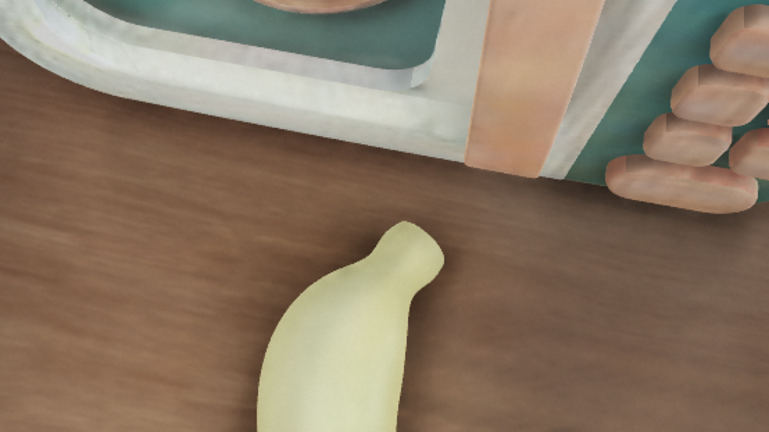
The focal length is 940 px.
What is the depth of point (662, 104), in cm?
20.8
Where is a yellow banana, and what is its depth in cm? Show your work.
Pixel: (342, 320)
Opposite edges: (284, 312), (405, 347)
Size in pixels = √((405 − 284)² + (347 − 312)²) = 126 px
True size ≈ 3.0 cm
Depth = focal length × true size ÷ size in pixels = 940 × 3.0 ÷ 126 = 22.4 cm
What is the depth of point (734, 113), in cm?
19.6
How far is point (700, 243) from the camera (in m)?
0.257
